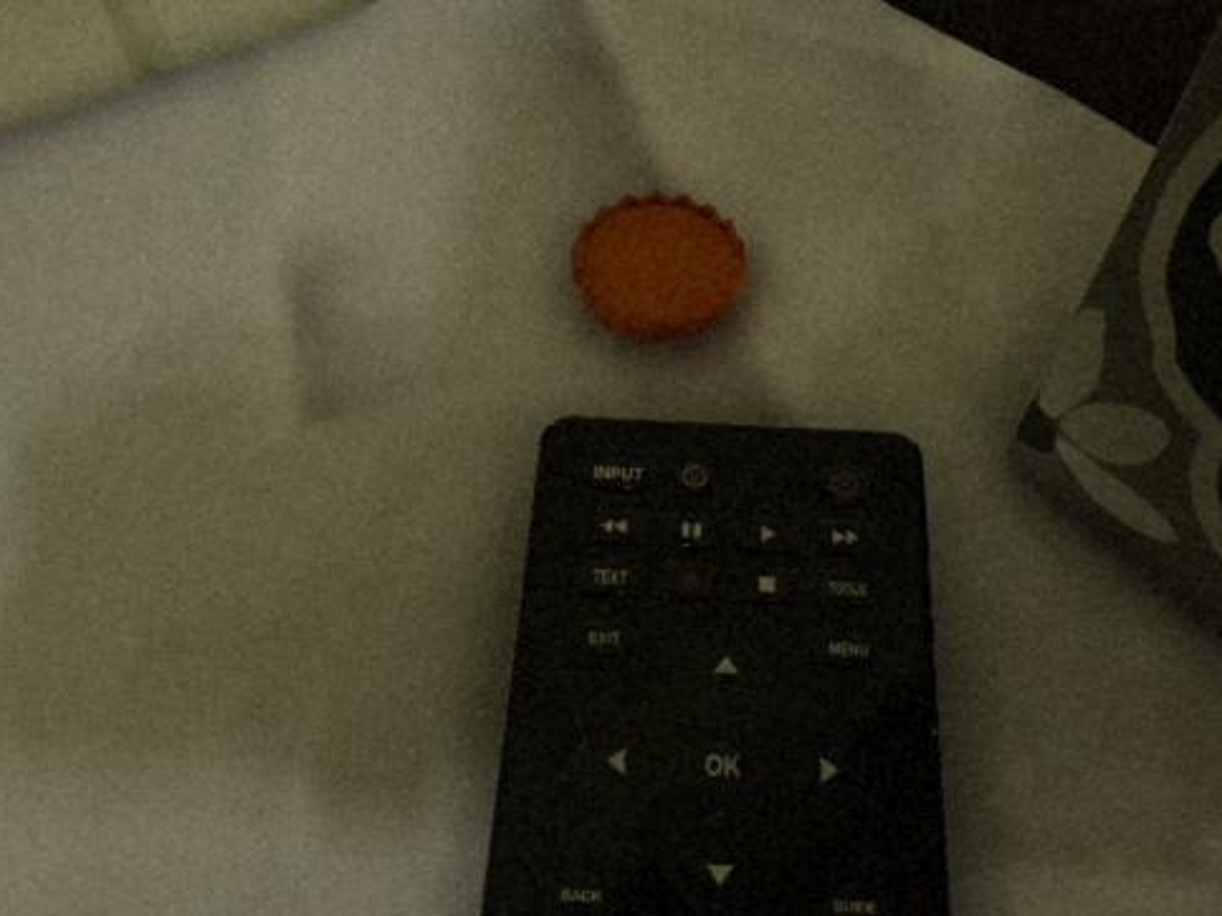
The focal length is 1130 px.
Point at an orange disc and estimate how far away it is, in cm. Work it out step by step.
Location: (641, 266)
Endpoints: (572, 252), (743, 281)
Span in the image = √((743 - 572)² + (281 - 252)²) = 173 px
Real span ≈ 3.2 cm
Depth = focal length × real span / span in the image = 1130 × 3.2 / 173 = 20.9 cm
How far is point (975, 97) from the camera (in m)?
0.24
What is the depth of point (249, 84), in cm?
23.3
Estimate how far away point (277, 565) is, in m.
0.18
